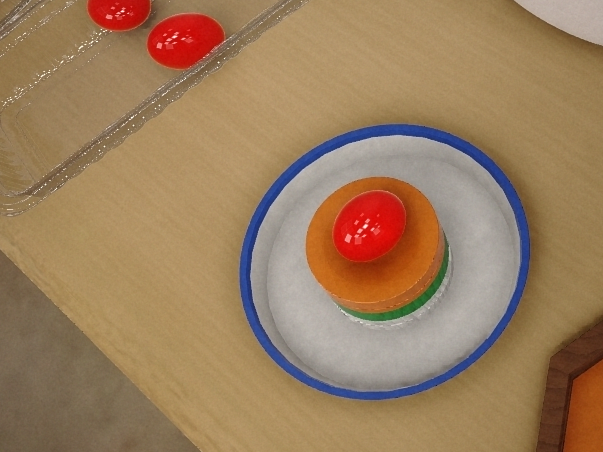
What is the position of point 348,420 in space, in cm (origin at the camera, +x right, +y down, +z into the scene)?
(2.0, 8.1, 47.9)

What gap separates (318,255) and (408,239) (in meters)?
0.037

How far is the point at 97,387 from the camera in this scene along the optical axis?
4.461ft

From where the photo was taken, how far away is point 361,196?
45.5cm

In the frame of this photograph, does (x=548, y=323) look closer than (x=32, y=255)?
Yes

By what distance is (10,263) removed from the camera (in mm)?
1469

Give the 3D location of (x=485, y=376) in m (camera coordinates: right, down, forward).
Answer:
(0.075, 0.061, 0.469)

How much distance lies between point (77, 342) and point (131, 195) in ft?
2.858

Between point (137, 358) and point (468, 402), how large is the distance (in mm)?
152

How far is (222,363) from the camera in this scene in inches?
19.93

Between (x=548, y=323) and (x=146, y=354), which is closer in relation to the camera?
(x=548, y=323)

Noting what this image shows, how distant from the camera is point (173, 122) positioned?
567 mm

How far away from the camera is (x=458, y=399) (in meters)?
0.469

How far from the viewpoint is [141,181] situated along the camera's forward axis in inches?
21.98

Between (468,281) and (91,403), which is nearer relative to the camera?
(468,281)

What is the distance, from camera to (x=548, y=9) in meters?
0.502

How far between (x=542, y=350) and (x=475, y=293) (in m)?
0.036
